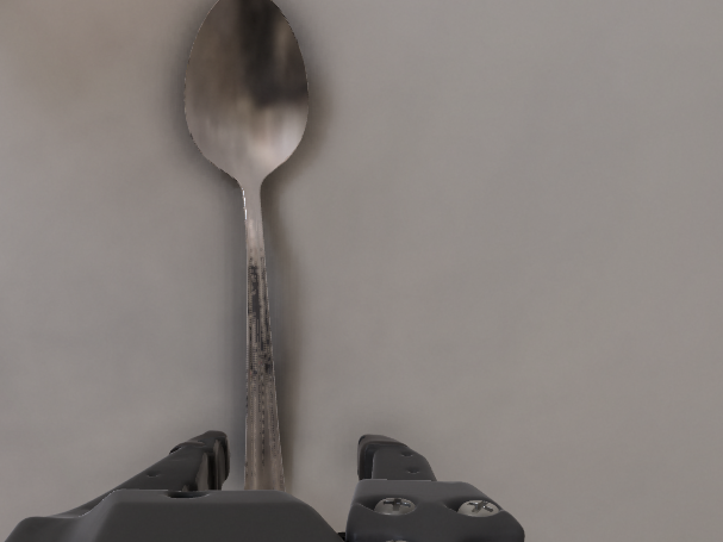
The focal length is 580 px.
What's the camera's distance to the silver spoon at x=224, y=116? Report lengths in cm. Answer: 14.8 centimeters
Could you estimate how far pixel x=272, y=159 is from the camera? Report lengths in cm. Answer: 15.1 centimeters
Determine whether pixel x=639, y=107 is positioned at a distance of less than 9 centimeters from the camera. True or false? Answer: false
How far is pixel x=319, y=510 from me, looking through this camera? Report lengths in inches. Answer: 6.6 inches
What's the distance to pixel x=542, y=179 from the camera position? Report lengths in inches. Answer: 6.8 inches
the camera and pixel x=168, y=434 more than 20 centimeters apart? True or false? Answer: false
